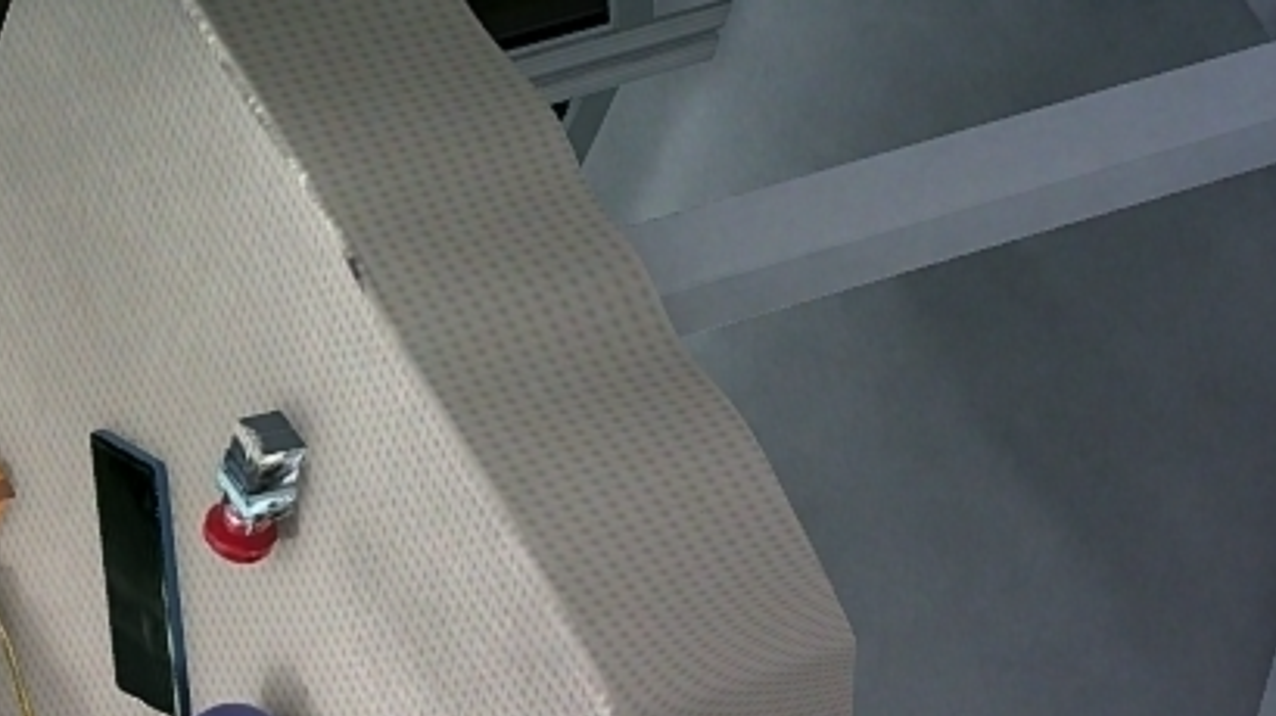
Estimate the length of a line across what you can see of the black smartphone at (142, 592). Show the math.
True size ≈ 15.8 cm
Edges: (126, 439), (155, 709)
Apparent size = √((155 − 126)² + (709 − 439)²) = 272 px
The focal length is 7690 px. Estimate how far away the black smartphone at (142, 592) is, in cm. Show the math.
Distance = focal length × true size / apparent size = 7690 × 15.8 / 272 = 446.7 cm
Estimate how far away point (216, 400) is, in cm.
412.6
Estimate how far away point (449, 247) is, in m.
3.975
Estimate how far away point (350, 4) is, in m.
4.068
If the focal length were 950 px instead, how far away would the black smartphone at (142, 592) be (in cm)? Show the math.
Distance = focal length × true size / apparent size = 950 × 15.8 / 272 = 55.2 cm
